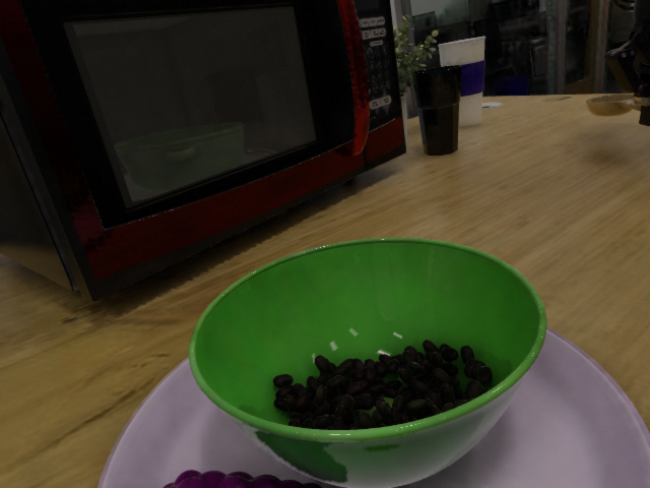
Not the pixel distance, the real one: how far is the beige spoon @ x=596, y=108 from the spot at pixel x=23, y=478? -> Roughly 0.78 metres.
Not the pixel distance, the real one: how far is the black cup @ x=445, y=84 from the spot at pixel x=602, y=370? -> Roughly 0.56 metres.
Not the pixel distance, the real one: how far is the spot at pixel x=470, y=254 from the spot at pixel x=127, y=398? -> Roughly 0.23 metres.
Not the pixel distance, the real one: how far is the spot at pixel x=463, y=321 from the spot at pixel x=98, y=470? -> Roughly 0.21 metres.
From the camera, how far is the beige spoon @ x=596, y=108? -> Roughly 0.68 metres.
